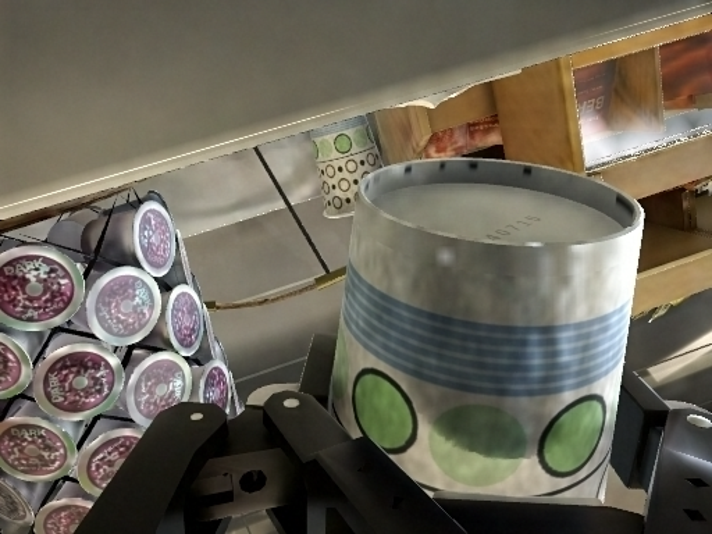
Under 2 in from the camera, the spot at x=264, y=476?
no
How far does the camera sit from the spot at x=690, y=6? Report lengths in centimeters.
6.0 cm
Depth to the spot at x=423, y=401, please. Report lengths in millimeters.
107 mm
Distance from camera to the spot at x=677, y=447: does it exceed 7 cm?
yes
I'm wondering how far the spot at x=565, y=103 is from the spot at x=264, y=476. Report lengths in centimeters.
33.9 cm
